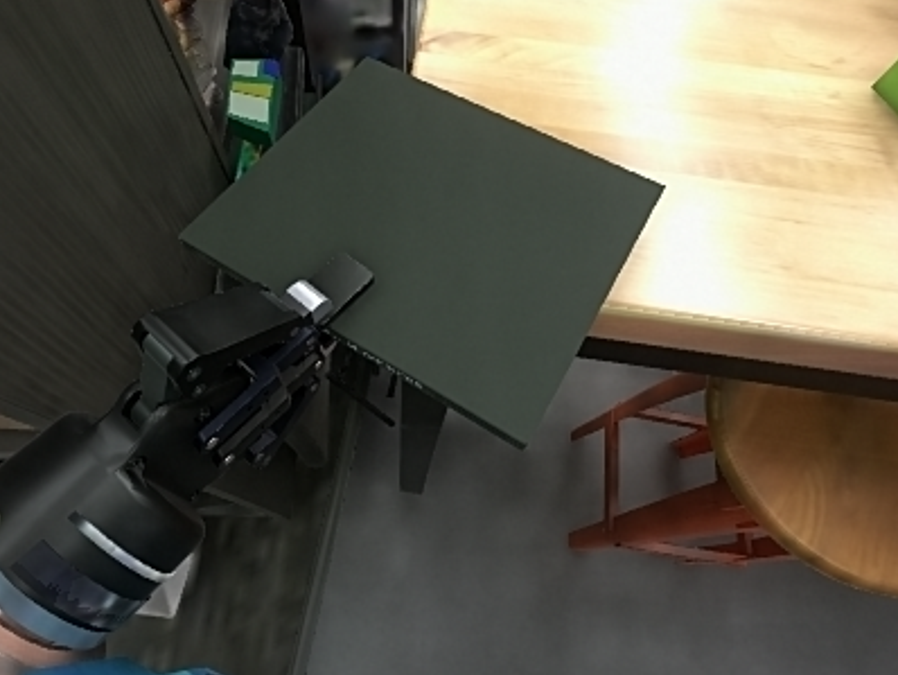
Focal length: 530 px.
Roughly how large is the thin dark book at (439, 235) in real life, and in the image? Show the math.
Real span ≈ 19.8 cm
Edges: (273, 146), (595, 319)
Apparent span = √((595 − 273)² + (319 − 146)²) = 366 px
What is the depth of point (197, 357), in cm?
17.4
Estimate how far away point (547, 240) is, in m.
0.272
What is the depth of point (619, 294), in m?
0.284
